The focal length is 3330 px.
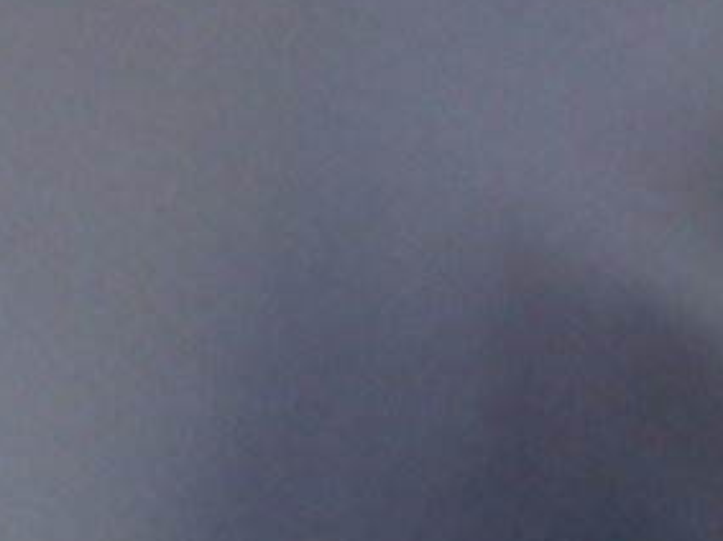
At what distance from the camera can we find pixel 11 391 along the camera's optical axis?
0.20 metres

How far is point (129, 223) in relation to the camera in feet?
0.69

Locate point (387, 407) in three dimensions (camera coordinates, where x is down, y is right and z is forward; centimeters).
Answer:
(0.9, 0.2, 21.4)

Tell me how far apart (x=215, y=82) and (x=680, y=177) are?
3.5 centimetres

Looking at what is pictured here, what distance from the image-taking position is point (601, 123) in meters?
0.23

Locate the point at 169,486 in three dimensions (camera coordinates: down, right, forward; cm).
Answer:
(1.3, -1.2, 20.6)

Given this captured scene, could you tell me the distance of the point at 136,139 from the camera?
21.0 cm

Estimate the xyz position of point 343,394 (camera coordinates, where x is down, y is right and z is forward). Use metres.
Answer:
(0.008, -0.001, 0.213)

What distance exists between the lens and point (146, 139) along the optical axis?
0.21 metres

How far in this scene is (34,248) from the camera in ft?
0.68

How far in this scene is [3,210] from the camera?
20.5 cm

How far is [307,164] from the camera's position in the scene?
0.707ft

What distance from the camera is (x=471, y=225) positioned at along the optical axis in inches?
8.66
